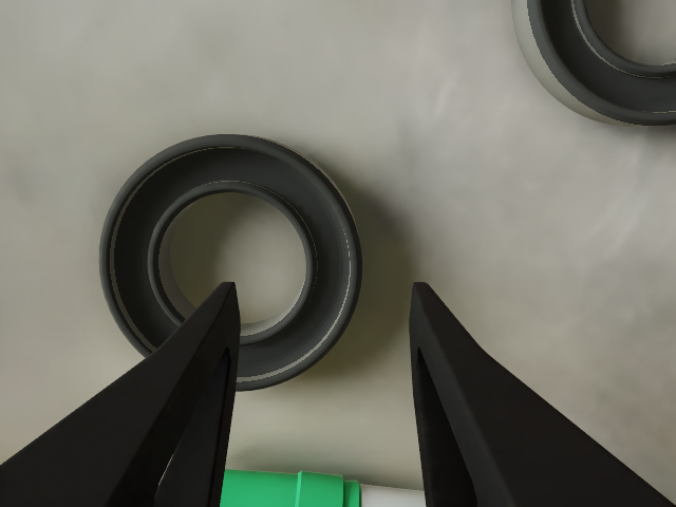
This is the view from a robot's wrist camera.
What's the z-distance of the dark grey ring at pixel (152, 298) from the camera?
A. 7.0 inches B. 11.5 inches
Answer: A
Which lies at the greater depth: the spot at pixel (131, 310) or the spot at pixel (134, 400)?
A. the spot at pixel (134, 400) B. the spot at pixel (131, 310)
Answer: B
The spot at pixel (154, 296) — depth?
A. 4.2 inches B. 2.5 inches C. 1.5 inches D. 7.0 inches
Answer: D
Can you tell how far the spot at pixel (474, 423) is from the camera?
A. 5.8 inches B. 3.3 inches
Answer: B
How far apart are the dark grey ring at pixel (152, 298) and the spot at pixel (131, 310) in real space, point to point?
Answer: 0.3 inches.
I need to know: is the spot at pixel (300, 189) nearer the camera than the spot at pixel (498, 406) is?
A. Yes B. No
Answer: B
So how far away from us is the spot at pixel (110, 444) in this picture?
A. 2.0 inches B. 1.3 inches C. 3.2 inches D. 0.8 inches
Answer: C
